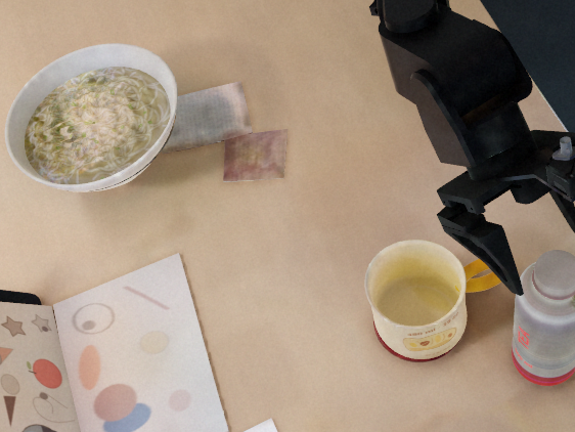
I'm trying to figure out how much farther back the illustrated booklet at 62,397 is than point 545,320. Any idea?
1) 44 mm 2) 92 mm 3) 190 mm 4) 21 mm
3
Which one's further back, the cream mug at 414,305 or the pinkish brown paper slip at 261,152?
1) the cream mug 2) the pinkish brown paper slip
2
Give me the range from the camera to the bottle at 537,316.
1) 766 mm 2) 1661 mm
1
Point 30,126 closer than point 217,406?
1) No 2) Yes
1
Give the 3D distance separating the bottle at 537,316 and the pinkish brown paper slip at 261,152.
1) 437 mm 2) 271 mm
1
